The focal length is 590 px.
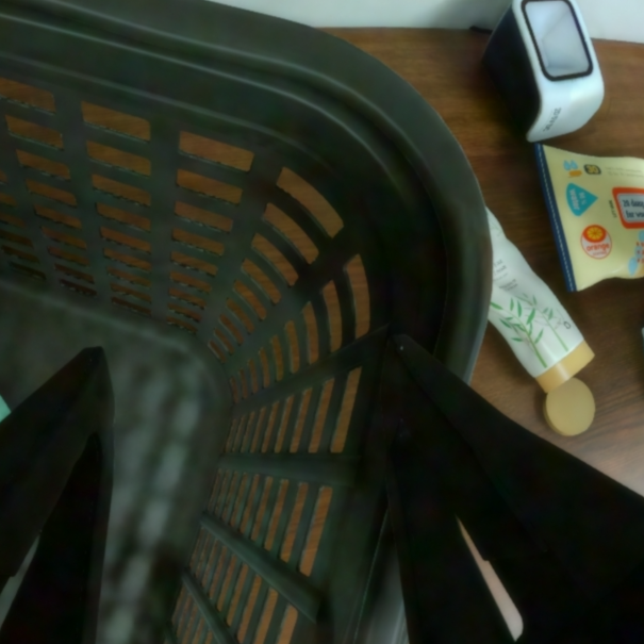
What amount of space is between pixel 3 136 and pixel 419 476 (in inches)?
7.73

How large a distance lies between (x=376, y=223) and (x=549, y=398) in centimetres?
33.8

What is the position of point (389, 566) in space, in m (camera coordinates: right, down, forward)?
(0.015, 0.053, 0.120)

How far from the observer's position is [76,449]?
7.8 cm

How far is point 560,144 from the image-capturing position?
528 millimetres

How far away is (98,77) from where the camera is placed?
0.517 feet

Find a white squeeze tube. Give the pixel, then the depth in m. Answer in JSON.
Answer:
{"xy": [519, 313], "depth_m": 0.423}

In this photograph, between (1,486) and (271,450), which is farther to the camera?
(271,450)

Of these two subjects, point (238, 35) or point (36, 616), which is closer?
point (36, 616)

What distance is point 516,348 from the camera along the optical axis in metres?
0.436

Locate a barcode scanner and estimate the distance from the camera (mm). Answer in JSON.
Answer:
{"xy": [530, 35], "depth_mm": 453}

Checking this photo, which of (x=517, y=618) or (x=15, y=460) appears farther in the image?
(x=517, y=618)

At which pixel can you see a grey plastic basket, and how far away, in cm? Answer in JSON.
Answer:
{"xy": [61, 21], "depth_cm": 14.1}

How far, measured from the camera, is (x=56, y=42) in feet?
0.476

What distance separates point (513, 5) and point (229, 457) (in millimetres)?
427

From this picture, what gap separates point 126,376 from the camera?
0.356 m

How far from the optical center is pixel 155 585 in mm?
330

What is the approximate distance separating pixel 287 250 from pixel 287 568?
111 mm

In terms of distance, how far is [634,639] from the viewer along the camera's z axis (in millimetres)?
15

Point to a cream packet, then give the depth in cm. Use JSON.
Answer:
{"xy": [606, 220], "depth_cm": 47.1}

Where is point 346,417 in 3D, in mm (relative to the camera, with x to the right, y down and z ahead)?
(18, 67, 413)
